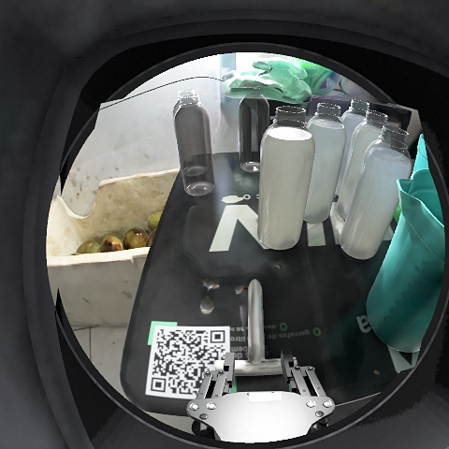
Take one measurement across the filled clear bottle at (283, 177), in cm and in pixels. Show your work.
Actual size ≈ 6.5 cm
Edge pixels: (259, 177), (310, 179)
Size in the image = √((310 - 259)² + (179 - 177)²) = 51 px
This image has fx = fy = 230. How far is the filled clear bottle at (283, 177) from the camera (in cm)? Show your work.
Distance = focal length × actual size / size in the image = 230 × 6.5 / 51 = 29.3 cm
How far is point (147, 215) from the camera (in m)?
1.05
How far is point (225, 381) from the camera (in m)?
0.14
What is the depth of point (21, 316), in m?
0.01
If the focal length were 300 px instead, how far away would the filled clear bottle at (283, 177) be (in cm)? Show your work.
Distance = focal length × actual size / size in the image = 300 × 6.5 / 51 = 38.2 cm
